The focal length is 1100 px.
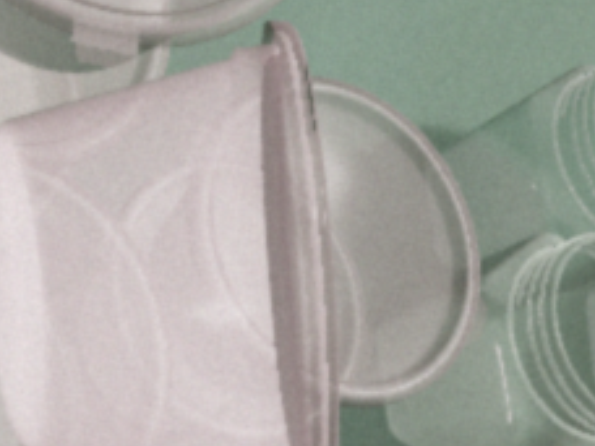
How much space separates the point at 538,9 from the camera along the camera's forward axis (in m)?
0.432

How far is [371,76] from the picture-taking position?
0.373 m

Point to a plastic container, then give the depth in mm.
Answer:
(183,280), 138 mm

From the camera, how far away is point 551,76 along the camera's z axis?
0.423 meters

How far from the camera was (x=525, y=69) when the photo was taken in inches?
16.40

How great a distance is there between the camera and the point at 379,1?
0.386 metres

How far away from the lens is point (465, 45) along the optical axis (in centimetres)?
40.3

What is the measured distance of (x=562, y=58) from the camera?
1.410ft

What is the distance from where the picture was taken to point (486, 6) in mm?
416
